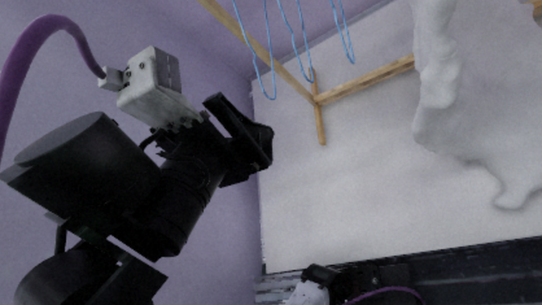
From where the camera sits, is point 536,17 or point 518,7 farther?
point 536,17

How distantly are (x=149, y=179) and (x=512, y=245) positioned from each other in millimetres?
613

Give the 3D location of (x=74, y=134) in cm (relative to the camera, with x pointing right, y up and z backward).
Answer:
(-11.5, 0.9, -18.3)

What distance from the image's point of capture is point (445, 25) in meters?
0.24

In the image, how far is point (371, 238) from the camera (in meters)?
0.58

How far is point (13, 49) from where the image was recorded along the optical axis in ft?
0.39

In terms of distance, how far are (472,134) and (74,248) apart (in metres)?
0.60

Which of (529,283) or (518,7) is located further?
(518,7)

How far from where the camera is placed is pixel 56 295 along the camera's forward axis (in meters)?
0.18

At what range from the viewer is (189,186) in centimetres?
24.7

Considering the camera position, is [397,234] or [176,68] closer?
[176,68]

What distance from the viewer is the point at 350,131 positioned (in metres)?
0.70

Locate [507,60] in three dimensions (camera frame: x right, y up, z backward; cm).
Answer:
(46.4, 18.0, -42.1)

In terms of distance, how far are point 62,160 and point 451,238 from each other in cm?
62.0

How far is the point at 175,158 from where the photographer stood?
8.56 inches

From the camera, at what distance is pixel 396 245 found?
1.751 ft

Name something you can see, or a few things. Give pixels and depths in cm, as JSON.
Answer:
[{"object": "white cloth", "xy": [462, 30], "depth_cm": 40.1}]

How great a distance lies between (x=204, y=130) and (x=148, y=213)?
0.10m
